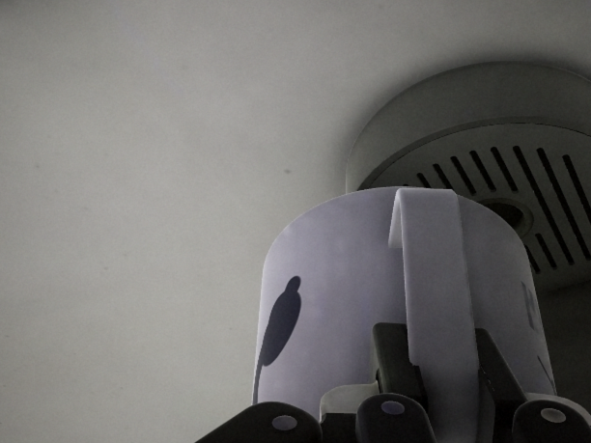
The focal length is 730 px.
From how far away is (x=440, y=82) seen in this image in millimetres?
245

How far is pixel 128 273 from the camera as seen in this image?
0.348 metres

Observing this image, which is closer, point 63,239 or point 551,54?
point 551,54

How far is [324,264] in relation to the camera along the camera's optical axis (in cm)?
20.5

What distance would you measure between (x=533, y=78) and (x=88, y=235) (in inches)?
7.84

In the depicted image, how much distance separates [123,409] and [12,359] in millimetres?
78

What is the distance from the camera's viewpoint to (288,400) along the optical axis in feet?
0.610

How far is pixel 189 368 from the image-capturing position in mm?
414

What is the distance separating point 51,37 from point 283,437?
0.183m

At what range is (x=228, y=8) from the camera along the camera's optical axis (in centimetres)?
23.6

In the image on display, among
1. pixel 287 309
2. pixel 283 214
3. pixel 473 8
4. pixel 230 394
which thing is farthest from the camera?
pixel 230 394

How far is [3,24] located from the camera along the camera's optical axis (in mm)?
244

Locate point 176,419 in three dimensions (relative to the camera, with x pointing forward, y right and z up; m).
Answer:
(0.464, -0.075, -0.125)

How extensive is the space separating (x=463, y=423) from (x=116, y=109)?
180 millimetres

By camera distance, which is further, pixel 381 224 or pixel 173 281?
pixel 173 281

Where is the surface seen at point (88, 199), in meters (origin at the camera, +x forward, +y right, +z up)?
(0.309, -0.087, 0.009)

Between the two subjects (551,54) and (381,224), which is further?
(551,54)

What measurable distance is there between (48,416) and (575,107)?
0.378 meters

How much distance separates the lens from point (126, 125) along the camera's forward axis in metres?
0.276

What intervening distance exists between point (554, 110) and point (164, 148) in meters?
0.143

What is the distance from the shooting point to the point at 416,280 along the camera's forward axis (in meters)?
0.157

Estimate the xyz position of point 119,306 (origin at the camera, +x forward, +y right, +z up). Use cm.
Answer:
(37.0, -8.9, -4.3)

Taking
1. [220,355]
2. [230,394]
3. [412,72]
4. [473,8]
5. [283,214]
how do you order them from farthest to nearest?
1. [230,394]
2. [220,355]
3. [283,214]
4. [412,72]
5. [473,8]
